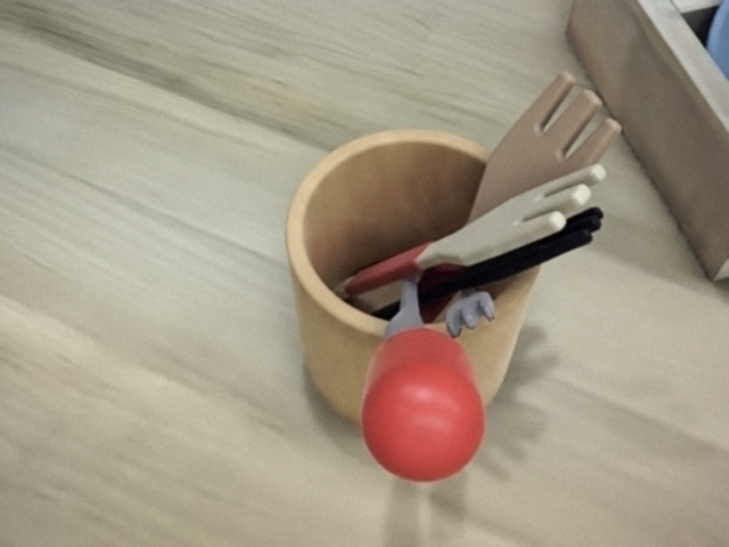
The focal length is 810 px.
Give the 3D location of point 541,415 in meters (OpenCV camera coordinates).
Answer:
(0.048, 0.038, 0.217)

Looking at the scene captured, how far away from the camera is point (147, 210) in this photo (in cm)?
25.4

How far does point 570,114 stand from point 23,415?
0.160 m

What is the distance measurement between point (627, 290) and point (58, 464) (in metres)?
0.165

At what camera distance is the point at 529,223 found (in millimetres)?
143

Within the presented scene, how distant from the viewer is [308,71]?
287 millimetres

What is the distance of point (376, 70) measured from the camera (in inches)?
11.28

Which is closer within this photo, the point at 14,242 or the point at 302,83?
the point at 14,242

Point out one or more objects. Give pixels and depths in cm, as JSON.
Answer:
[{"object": "red handled utensil", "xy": [415, 396], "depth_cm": 10.3}, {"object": "brown toy fork", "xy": [510, 174], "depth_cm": 18.0}, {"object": "grey toy fork", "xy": [474, 310], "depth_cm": 14.3}, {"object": "pale toy fork", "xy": [532, 215], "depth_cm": 14.9}]

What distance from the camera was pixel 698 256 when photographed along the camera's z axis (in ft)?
0.793

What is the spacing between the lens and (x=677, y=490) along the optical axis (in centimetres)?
20.6

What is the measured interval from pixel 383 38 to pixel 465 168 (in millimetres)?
117

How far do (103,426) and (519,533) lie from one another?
112 millimetres

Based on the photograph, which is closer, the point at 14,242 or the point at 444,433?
the point at 444,433

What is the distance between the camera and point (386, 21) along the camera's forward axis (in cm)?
30.0

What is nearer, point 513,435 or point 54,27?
point 513,435

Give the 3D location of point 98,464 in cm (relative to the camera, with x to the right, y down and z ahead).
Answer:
(-6.9, 5.0, 21.1)

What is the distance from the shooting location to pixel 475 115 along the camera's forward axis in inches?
10.82
